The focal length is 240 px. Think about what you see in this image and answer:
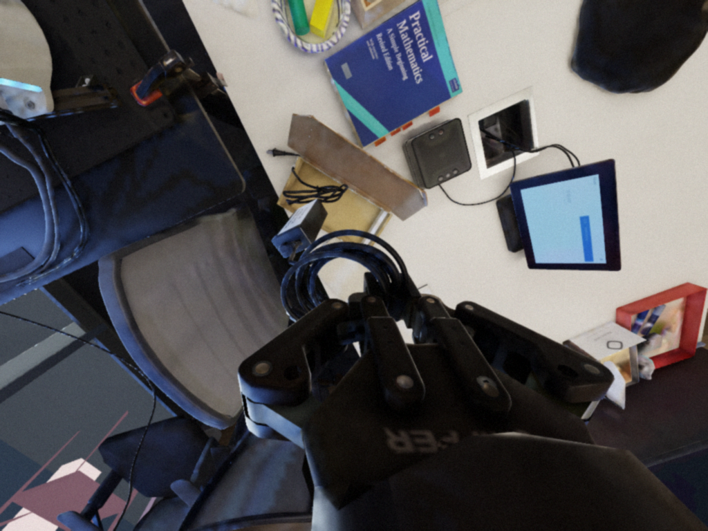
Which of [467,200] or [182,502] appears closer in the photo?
[467,200]

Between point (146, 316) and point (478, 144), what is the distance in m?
0.83

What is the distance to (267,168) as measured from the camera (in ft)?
1.95

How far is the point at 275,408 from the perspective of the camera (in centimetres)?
7.6

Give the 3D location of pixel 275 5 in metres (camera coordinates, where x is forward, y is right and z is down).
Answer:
(0.457, -0.149, -0.493)

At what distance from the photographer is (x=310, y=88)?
0.54 meters

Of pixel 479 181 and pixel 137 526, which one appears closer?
pixel 479 181

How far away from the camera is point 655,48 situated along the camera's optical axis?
0.52m

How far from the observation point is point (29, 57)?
329 millimetres

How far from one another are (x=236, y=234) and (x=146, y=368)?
0.40 m

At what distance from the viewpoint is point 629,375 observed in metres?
0.83

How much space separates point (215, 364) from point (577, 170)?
0.91 metres

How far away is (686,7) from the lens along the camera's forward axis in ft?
1.62

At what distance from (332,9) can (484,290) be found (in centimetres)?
80.4

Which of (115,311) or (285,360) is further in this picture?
(115,311)

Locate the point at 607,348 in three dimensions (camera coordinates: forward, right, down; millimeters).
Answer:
(782, 825, 269)

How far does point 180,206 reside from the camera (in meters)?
0.47
